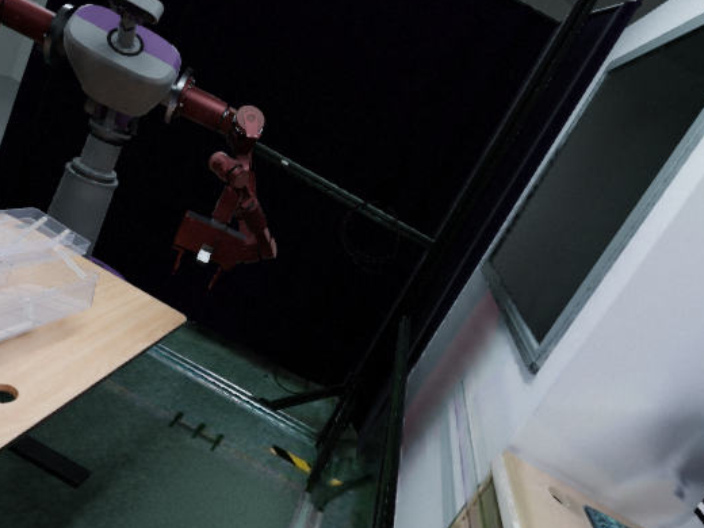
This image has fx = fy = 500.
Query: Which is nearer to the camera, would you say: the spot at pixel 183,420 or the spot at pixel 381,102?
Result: the spot at pixel 183,420
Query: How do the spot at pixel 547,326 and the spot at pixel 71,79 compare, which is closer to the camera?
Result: the spot at pixel 547,326
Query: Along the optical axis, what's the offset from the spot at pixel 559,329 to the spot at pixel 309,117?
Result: 0.91 metres
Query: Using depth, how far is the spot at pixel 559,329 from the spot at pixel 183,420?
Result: 1.41 metres
